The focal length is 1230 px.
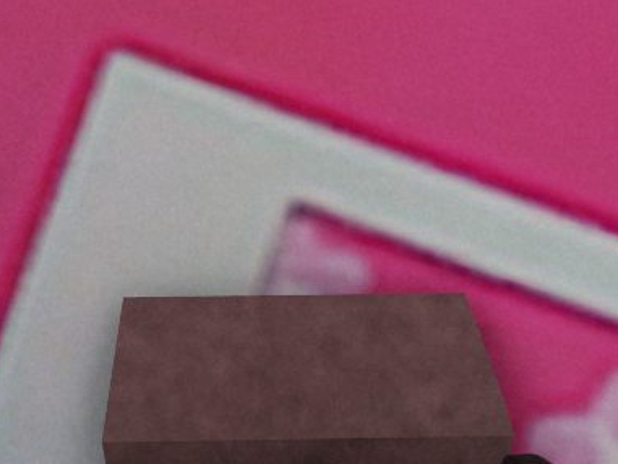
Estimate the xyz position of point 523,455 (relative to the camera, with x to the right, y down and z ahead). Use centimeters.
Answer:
(1.8, 1.9, 10.9)

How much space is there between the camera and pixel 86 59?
0.157 meters

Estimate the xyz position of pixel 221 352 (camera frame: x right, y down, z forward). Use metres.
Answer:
(-0.011, 0.015, 0.149)

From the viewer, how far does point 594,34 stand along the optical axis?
0.545 feet

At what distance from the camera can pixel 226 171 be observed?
0.520 ft

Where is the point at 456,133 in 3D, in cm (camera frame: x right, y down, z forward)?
(1.9, -1.3, 16.3)

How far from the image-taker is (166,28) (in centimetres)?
15.9

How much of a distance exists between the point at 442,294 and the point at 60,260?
0.049 metres

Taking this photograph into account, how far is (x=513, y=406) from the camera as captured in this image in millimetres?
161

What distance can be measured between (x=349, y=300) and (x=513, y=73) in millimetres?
37

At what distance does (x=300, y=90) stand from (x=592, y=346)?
0.050m

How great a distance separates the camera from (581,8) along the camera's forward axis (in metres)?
0.166

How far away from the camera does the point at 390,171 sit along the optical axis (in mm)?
161

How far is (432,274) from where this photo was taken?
0.161 meters

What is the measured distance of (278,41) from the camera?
6.33 inches
